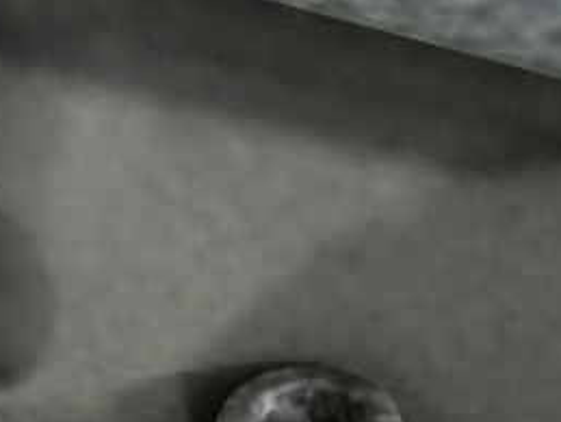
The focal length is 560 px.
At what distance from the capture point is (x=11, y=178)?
74mm

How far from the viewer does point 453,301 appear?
0.08 m

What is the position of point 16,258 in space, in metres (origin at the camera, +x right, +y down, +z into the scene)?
(-0.037, 0.007, 0.078)

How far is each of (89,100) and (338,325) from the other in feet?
0.15

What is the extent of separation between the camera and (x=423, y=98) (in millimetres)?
70

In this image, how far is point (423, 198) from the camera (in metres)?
0.07

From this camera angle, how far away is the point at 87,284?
8.0 cm

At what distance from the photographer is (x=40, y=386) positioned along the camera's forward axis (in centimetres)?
8.6

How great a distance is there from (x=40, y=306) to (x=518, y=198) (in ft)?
0.23

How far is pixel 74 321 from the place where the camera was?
0.269ft

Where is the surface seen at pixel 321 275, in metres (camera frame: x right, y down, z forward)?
(0.006, 0.010, 0.079)

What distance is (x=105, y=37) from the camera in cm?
6.8

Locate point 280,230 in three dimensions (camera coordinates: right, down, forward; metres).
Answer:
(0.000, 0.003, 0.076)

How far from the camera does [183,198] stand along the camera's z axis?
0.246 feet
